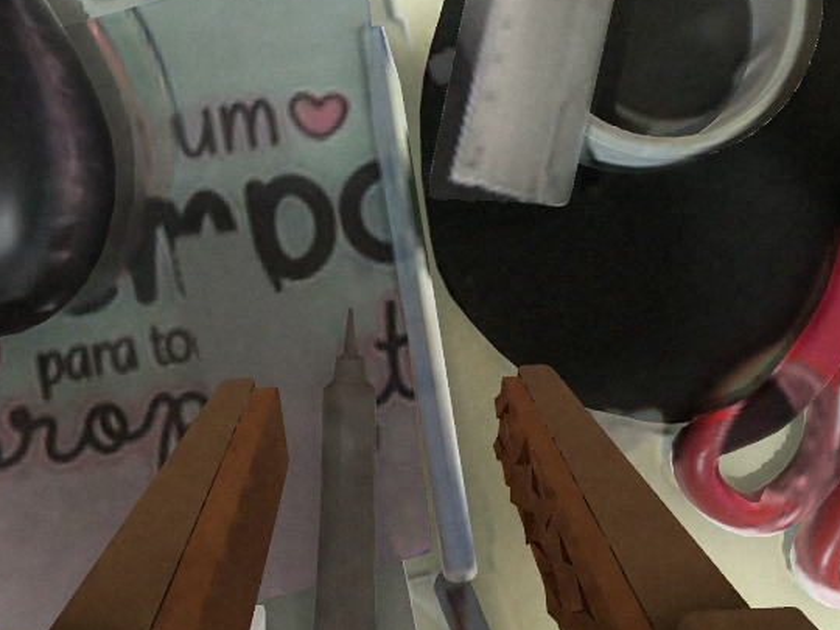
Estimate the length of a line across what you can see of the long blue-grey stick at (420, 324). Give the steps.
True size ≈ 16.2 cm
Edge pixels: (374, 26), (461, 581)
Apparent size = √((461 - 374)² + (581 - 26)²) = 562 px
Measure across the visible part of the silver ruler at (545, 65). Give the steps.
True size ≈ 3.8 cm
Edge pixels: (455, 47), (597, 76)
Apparent size = √((597 - 455)² + (76 - 47)²) = 145 px
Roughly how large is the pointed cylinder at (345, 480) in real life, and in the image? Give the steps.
True size ≈ 8.0 cm
Edge pixels: (345, 330), (345, 610)
Apparent size = 610 - 330 = 280 px
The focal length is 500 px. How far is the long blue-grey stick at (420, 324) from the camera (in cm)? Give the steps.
Distance from the camera = focal length · true size / apparent size = 500 · 16.2 / 562 = 14.4 cm
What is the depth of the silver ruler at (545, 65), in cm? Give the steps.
Distance from the camera = focal length · true size / apparent size = 500 · 3.8 / 145 = 13.1 cm
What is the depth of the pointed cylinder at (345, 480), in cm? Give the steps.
Distance from the camera = focal length · true size / apparent size = 500 · 8.0 / 280 = 14.3 cm
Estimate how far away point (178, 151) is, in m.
0.14
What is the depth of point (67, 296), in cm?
13.1
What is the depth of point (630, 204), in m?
0.15
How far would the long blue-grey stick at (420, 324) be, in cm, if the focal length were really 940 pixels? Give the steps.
Distance from the camera = focal length · true size / apparent size = 940 · 16.2 / 562 = 27.1 cm
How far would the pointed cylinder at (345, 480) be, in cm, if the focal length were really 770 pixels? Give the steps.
Distance from the camera = focal length · true size / apparent size = 770 · 8.0 / 280 = 22.0 cm
